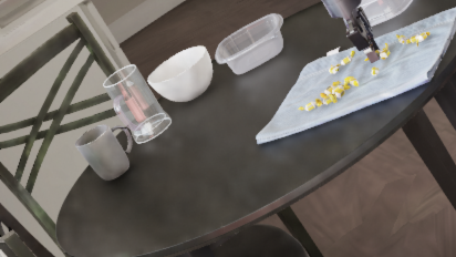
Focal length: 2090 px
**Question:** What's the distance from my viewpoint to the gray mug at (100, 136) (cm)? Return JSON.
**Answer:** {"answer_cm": 466}

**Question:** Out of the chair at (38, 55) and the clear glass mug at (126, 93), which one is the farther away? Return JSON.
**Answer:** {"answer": "chair"}

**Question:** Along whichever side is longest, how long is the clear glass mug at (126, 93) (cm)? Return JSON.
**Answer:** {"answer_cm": 18}

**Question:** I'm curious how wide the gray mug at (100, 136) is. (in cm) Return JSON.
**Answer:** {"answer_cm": 12}

